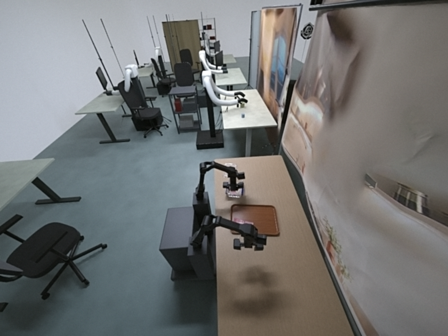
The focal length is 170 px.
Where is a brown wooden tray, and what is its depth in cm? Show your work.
Location: (268, 218)
Endpoints: (230, 218), (277, 220)
Span in the image = sqrt((277 - 230)^2 + (220 - 218)^2) = 47 px
Actual span: about 38.8 cm
Depth = focal length * actual span / span in the image = 170 * 38.8 / 47 = 140.3 cm
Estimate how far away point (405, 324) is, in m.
0.589
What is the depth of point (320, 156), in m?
1.130
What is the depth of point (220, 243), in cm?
128.9
